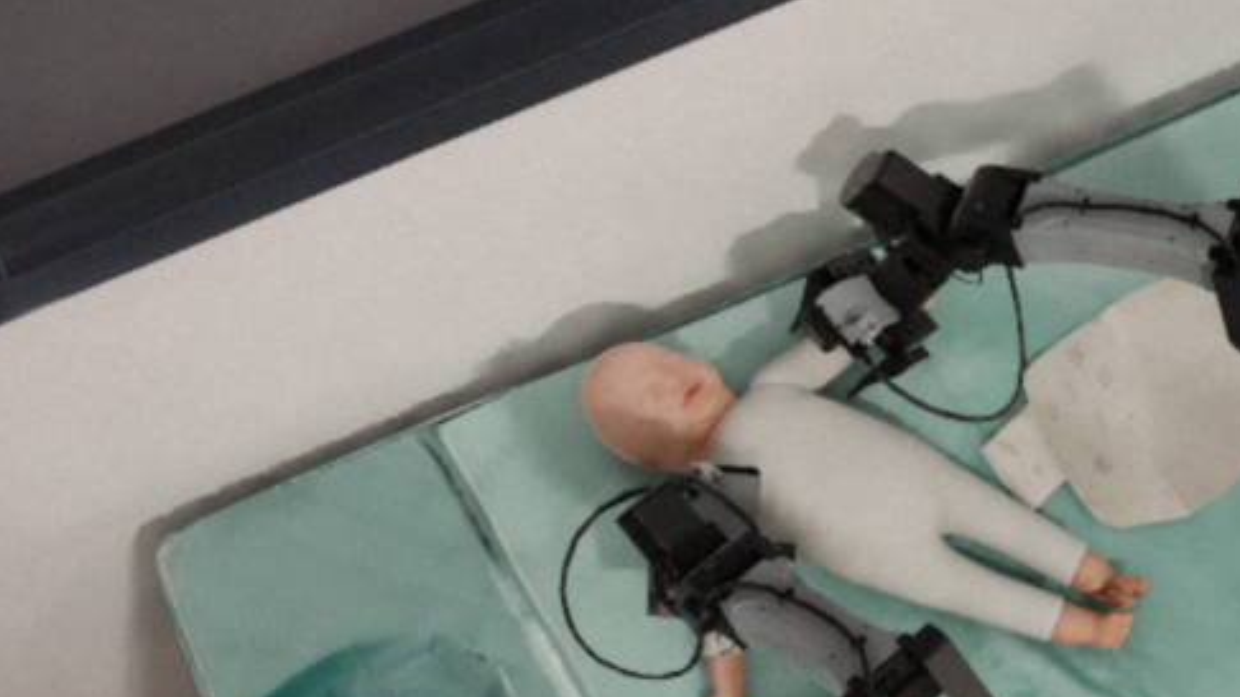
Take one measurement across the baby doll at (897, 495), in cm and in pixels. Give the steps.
True size ≈ 51.3 cm
Edges: (627, 342), (1130, 628)
Apparent size = √((1130 - 627)² + (628 - 342)²) = 579 px
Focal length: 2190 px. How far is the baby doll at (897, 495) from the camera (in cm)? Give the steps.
Depth = focal length · true size / apparent size = 2190 · 51.3 / 579 = 194.0 cm
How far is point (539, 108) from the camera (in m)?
1.794
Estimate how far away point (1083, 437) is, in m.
2.029
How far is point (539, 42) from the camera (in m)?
1.735
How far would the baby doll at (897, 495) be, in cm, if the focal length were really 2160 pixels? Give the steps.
Depth = focal length · true size / apparent size = 2160 · 51.3 / 579 = 191.4 cm
